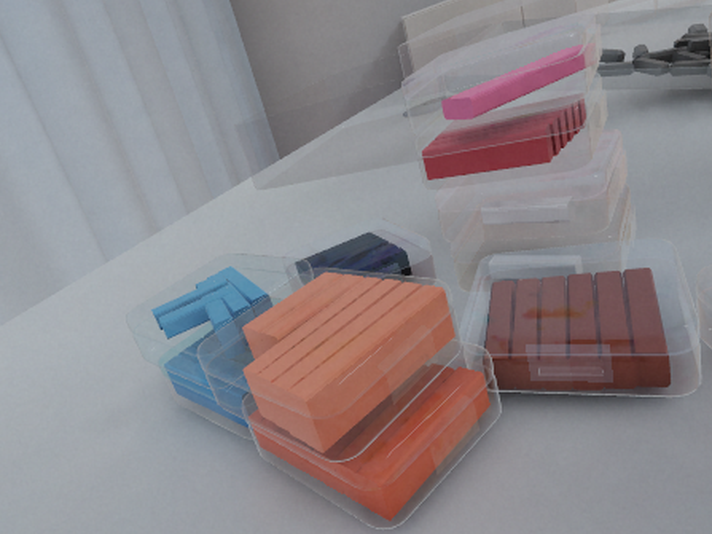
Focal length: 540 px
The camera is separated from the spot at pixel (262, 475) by 15.2 cm.
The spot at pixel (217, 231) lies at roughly 39.8 cm from the camera.
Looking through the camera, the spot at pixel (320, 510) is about 13.7 cm away.
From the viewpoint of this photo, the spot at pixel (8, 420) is 21.1 cm away.
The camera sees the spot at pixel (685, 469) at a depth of 13.3 cm.
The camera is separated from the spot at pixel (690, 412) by 14.8 cm.
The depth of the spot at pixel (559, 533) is 12.3 cm.
